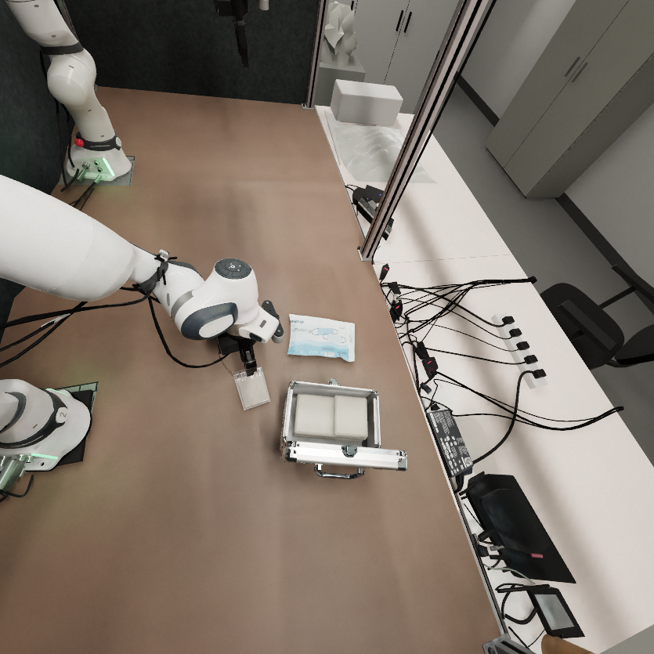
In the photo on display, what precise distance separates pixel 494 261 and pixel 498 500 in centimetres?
100.6

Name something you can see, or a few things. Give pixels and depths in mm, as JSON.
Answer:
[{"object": "silver case", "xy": [348, 451], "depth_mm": 633}]

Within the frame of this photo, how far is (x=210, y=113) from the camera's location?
1.544 metres

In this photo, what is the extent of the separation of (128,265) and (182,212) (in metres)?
0.919

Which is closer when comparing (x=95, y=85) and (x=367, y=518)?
(x=367, y=518)

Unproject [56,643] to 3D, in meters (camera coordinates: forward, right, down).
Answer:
(0.653, -0.522, 0.603)

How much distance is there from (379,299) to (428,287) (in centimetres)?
24.0

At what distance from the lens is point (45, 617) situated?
0.664 meters

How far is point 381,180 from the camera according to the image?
61.64 inches

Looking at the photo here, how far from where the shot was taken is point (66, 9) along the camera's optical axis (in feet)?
3.960

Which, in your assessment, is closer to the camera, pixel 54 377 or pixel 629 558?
pixel 54 377

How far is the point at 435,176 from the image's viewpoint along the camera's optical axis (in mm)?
1688

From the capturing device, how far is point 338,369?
1.028 m

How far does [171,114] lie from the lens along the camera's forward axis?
4.856ft

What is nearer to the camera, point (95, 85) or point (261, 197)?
point (261, 197)

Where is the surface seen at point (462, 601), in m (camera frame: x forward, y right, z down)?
(0.815, 0.328, 0.655)

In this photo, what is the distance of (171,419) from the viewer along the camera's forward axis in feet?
2.839

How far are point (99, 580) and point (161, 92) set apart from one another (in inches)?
79.43
